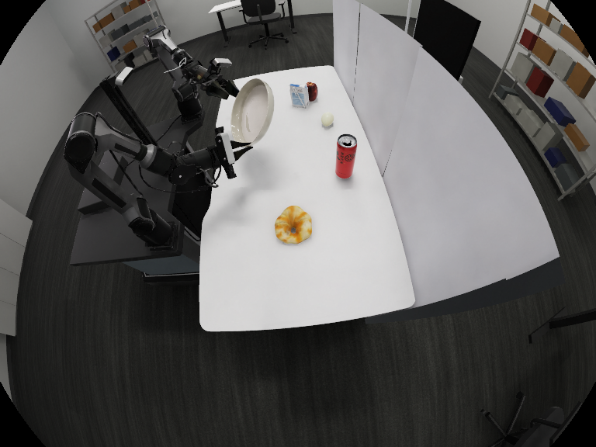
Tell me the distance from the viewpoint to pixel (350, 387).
104.2 cm
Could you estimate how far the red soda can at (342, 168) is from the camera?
66.6 cm
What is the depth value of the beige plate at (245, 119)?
66.4 cm
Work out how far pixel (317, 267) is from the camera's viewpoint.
60.8 cm
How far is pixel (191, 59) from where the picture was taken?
61.9 cm
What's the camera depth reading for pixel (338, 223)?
65.5 cm
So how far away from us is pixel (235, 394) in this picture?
106.7 cm
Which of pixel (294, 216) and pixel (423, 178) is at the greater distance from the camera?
pixel (294, 216)
